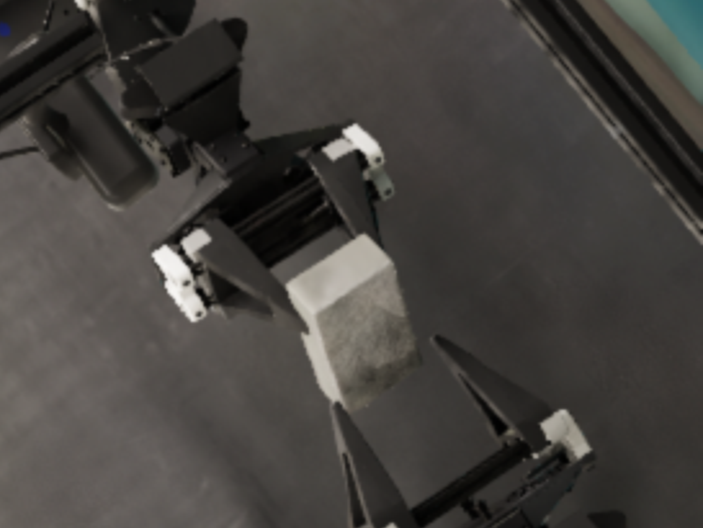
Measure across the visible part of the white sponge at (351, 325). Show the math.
Real span: about 6.4 cm
Opposite edges: (304, 341), (406, 307)
Apparent span = sqrt((406 - 304)^2 + (341 - 307)^2) = 108 px
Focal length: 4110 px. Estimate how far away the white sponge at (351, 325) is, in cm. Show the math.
Depth = focal length * real span / apparent span = 4110 * 6.4 / 108 = 243.6 cm
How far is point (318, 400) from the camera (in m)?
2.736
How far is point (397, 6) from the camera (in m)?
2.844
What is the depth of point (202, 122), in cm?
246.9
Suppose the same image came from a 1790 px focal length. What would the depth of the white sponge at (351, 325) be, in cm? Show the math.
Depth = focal length * real span / apparent span = 1790 * 6.4 / 108 = 106.1 cm
